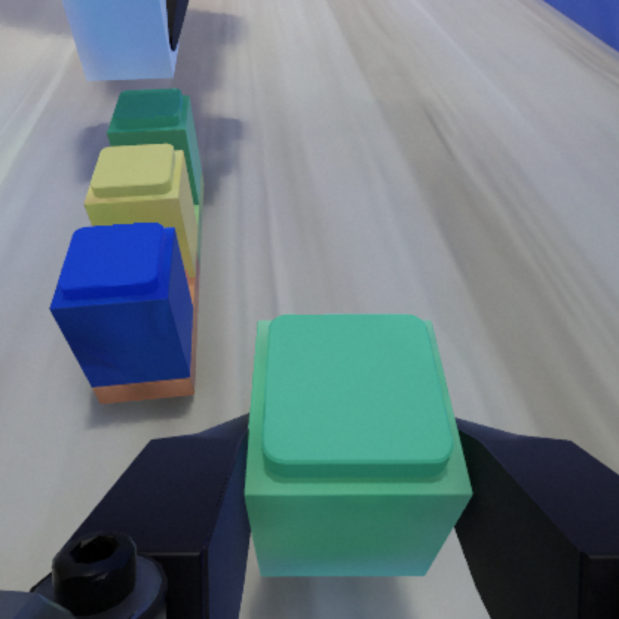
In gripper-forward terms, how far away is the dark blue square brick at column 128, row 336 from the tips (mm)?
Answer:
45
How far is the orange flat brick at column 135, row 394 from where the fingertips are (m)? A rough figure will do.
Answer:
0.09
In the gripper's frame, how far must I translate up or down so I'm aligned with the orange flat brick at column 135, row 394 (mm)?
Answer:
down: 14
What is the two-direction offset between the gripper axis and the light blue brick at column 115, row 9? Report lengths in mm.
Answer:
left: 71; up: 114
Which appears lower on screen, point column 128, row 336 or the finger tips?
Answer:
the finger tips
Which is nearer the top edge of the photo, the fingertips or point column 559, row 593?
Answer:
the fingertips
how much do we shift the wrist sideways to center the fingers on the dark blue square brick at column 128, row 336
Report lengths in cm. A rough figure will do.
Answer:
left: 6
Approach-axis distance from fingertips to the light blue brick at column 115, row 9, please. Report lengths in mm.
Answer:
74
